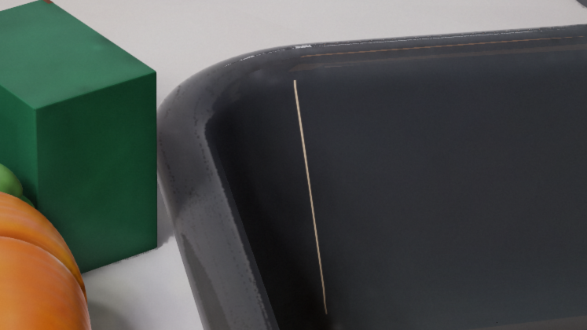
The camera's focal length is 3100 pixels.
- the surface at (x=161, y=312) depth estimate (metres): 0.568
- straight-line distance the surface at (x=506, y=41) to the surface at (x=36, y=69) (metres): 0.129
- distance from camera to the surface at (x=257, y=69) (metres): 0.646
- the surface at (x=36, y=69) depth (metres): 0.570
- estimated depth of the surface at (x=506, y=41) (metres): 0.659
